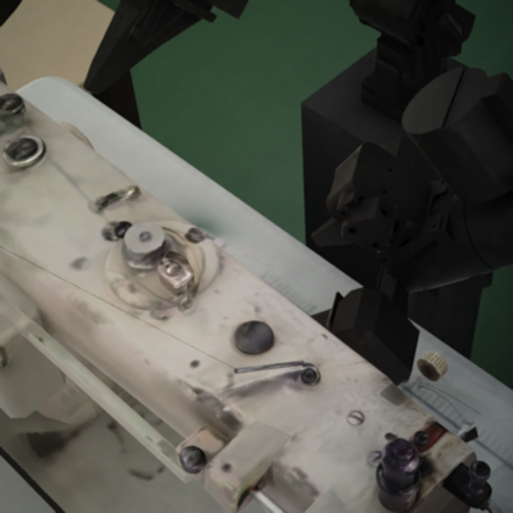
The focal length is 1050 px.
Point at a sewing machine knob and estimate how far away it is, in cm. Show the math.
Pixel: (402, 494)
Edge pixels: (376, 474), (420, 474)
Size in pixels = 420 - 376 = 44 px
Real size ≈ 2.0 cm
Distance = focal length × real size / size in pixels = 1050 × 2.0 / 44 = 47.7 cm
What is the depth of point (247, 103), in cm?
205.0
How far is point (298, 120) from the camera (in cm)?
200.9
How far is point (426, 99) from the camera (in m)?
0.629
